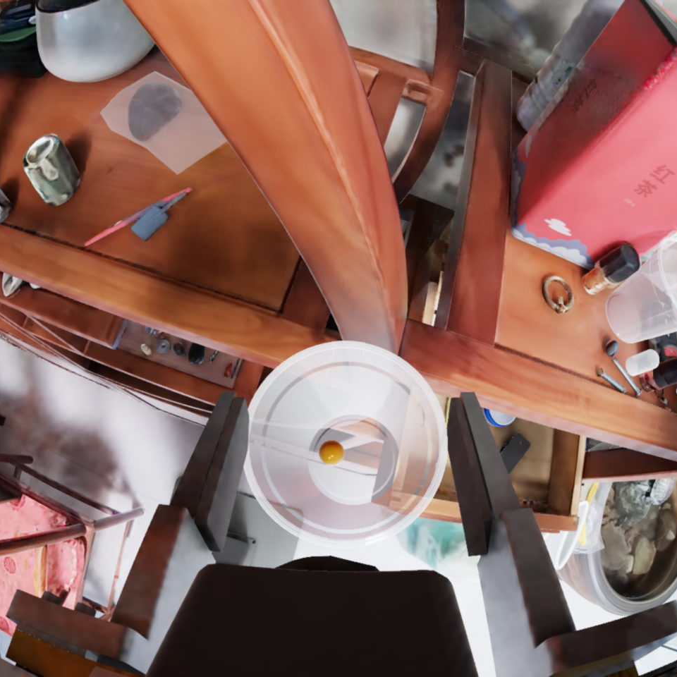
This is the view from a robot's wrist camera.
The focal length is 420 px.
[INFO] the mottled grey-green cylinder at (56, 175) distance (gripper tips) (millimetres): 285
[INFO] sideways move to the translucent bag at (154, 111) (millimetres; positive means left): 167
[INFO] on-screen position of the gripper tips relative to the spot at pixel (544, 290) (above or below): below
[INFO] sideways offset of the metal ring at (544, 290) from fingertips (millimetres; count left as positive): -121
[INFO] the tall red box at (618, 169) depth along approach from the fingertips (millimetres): 111
